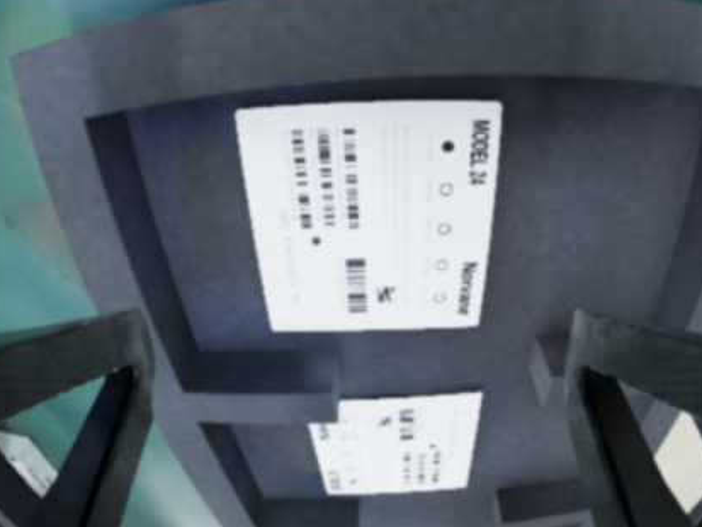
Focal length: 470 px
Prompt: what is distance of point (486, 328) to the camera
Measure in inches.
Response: around 6.4in

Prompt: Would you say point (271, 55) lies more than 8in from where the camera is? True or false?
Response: false

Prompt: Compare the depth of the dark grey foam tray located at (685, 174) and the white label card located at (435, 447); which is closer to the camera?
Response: the dark grey foam tray

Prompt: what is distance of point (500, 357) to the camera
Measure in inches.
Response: around 6.8in

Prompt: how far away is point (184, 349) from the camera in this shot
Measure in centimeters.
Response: around 16.0cm

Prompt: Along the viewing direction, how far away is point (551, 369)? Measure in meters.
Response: around 0.150m

